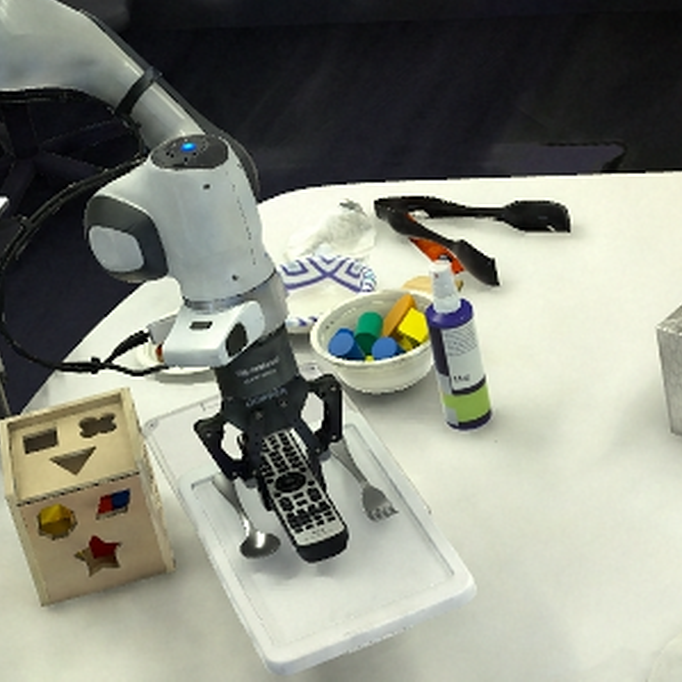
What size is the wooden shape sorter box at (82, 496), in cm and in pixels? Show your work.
Real size ≈ 19.7 cm
Endpoints: (57, 404), (108, 588)
Size in the image = √((108 − 57)² + (588 − 404)²) = 191 px
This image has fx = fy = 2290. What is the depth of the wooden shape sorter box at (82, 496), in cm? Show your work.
Depth = focal length × real size ÷ size in the image = 2290 × 19.7 ÷ 191 = 236.2 cm
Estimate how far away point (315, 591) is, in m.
2.043
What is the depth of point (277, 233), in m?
2.878
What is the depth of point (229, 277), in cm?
201.0
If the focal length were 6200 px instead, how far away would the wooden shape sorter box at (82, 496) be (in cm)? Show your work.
Depth = focal length × real size ÷ size in the image = 6200 × 19.7 ÷ 191 = 639.5 cm
